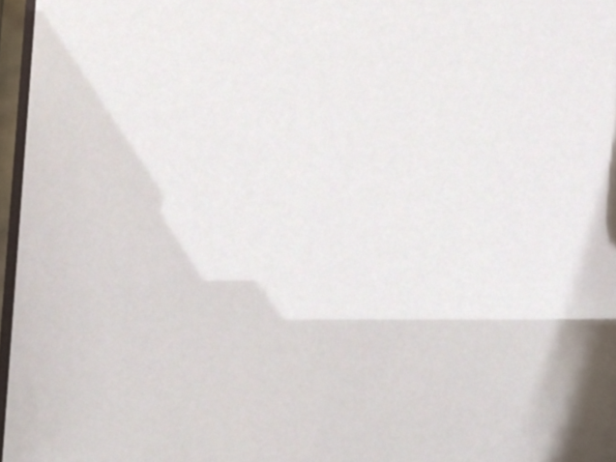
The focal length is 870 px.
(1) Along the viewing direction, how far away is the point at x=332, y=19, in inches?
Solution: It's roughly 3.5 in from the lens.
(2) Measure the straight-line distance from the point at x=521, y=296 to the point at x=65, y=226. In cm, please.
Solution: About 4.3 cm apart.
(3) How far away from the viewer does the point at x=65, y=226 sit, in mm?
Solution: Its depth is about 81 mm.
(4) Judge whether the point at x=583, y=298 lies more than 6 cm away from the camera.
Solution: yes
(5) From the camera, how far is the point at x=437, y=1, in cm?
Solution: 8.8 cm, roughly.
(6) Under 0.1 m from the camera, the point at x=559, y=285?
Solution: yes
